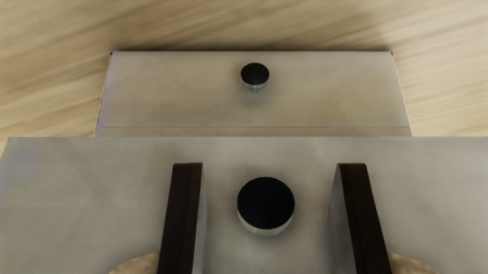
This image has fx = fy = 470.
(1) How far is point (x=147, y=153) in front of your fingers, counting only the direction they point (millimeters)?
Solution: Looks like 18 millimeters.
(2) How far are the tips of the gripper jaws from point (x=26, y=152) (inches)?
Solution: That's about 2.9 inches.
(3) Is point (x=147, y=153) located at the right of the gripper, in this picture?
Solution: No.
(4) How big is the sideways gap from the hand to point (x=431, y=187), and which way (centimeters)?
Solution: About 4.8 centimeters right, I think.
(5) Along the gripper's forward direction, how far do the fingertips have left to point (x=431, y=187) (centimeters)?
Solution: I'd say 0.7 centimeters.
